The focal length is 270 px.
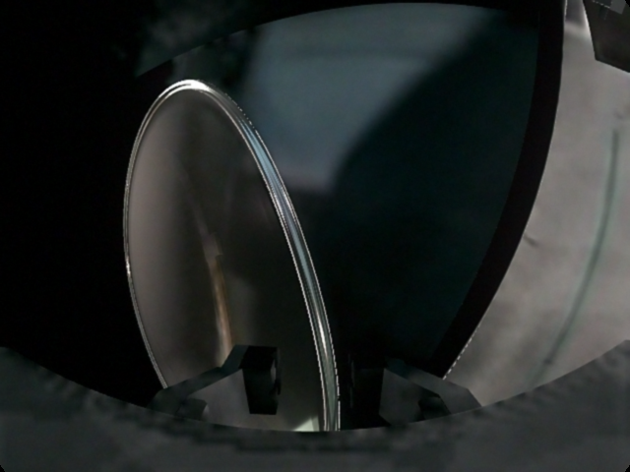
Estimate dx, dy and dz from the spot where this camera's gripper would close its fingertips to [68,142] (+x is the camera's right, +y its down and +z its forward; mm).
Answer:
(-319, -165, 142)

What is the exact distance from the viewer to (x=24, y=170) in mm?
188

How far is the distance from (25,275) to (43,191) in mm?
133

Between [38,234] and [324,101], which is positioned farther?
[38,234]

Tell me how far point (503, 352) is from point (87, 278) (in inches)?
19.49

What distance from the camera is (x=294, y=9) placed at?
0.075 meters

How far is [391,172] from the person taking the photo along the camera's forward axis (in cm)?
6.6

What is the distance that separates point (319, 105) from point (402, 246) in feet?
0.165

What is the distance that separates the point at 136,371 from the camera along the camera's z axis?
318mm

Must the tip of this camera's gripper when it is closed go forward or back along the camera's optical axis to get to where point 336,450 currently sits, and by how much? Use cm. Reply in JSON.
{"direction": "back", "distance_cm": 5.7}

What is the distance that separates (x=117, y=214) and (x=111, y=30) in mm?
302

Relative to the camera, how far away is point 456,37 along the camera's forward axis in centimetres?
4.8

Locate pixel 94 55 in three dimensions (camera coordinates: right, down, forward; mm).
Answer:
(-192, -158, 139)

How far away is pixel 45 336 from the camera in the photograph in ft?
0.860

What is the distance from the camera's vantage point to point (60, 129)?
8.34 inches

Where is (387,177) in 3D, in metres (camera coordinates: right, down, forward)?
(0.019, -0.015, 0.067)

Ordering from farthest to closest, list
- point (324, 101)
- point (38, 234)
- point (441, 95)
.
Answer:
point (38, 234) > point (324, 101) > point (441, 95)

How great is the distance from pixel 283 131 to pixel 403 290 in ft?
0.217

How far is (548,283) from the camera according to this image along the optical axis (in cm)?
8.3

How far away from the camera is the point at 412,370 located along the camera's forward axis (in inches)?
2.46

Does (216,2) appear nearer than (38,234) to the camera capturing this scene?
Yes

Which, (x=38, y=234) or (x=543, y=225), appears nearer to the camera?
(x=543, y=225)

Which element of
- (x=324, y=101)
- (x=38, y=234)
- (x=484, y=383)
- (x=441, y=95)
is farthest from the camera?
(x=38, y=234)

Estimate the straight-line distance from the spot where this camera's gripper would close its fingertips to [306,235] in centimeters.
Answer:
4.4

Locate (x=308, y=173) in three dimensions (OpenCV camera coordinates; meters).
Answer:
(-0.002, -0.020, 0.084)

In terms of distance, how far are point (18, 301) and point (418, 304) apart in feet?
1.655

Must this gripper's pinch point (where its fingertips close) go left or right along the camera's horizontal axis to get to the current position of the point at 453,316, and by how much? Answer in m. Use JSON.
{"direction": "right", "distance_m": 0.035}
